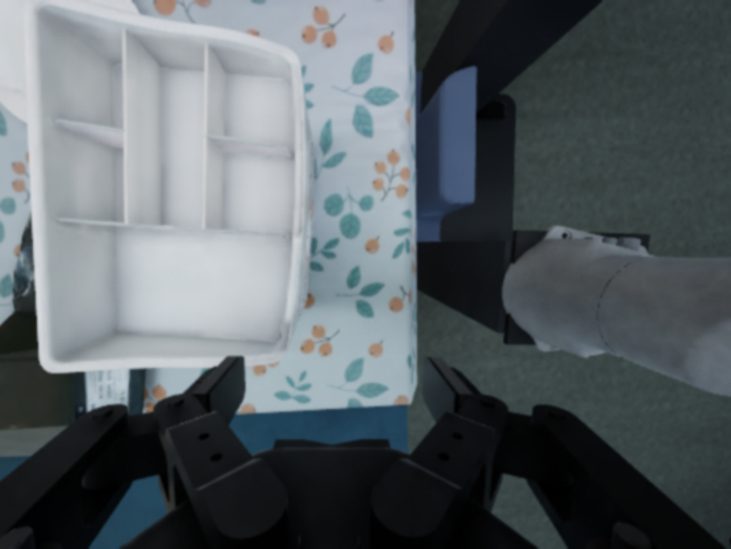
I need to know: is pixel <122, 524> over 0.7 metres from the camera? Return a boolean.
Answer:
False
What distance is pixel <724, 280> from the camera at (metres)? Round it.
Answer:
0.23 metres.
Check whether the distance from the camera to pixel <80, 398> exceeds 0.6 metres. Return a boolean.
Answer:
False
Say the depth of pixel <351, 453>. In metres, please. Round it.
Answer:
0.07 metres.
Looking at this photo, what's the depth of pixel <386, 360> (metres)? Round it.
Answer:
0.44 metres.
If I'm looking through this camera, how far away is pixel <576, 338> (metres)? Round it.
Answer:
0.37 metres.
